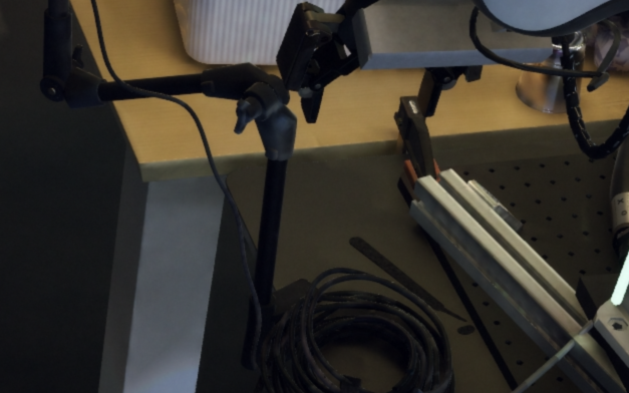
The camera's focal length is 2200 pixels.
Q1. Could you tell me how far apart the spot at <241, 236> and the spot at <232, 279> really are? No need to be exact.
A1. about 1.4 m

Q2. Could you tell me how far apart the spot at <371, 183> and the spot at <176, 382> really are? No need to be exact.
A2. about 0.3 m

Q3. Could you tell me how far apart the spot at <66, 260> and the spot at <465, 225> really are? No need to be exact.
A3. about 1.3 m

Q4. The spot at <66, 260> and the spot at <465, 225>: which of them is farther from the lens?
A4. the spot at <66, 260>

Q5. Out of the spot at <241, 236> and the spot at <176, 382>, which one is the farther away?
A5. the spot at <176, 382>

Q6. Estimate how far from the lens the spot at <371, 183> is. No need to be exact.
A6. about 2.0 m

